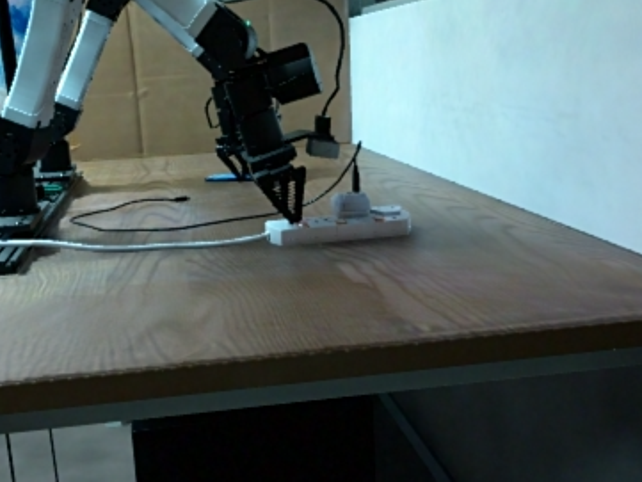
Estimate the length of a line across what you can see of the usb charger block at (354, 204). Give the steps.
Real span ≈ 5.7 cm
Edges: (330, 206), (369, 203)
Span in the image = √((369 − 330)² + (206 − 203)²) = 39 px
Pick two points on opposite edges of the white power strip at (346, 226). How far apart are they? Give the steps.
Real span ≈ 19.9 cm
Edges: (266, 234), (410, 221)
Span in the image = √((410 − 266)² + (234 − 221)²) = 145 px
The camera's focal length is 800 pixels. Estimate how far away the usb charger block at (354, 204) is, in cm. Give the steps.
Distance from the camera = focal length × real span / span in the image = 800 × 5.7 / 39 = 116.9 cm
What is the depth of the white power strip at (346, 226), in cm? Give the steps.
Distance from the camera = focal length × real span / span in the image = 800 × 19.9 / 145 = 109.8 cm
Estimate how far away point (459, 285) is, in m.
0.860
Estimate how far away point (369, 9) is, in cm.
221.9
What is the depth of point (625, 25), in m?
0.950
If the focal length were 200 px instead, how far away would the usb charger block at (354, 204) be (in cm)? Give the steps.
Distance from the camera = focal length × real span / span in the image = 200 × 5.7 / 39 = 29.2 cm
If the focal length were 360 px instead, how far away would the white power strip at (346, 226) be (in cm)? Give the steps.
Distance from the camera = focal length × real span / span in the image = 360 × 19.9 / 145 = 49.4 cm
